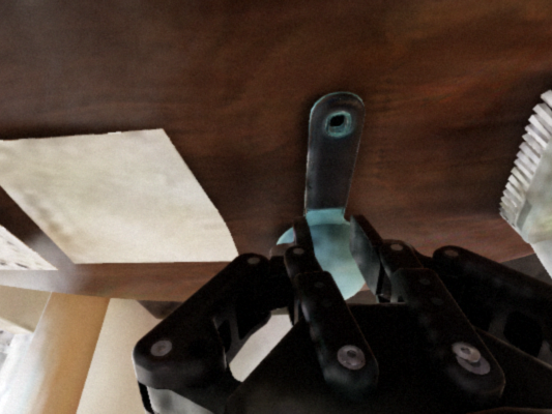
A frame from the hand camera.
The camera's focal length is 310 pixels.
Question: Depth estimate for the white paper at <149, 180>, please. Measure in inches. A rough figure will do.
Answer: 6

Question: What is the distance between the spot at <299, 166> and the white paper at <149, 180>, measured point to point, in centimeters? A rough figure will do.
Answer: 8

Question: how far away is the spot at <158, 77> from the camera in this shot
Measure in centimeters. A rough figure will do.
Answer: 12

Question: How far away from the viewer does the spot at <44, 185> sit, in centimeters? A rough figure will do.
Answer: 16

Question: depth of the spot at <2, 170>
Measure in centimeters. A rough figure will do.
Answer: 14

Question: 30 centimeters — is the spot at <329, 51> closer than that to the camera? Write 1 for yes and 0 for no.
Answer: 1

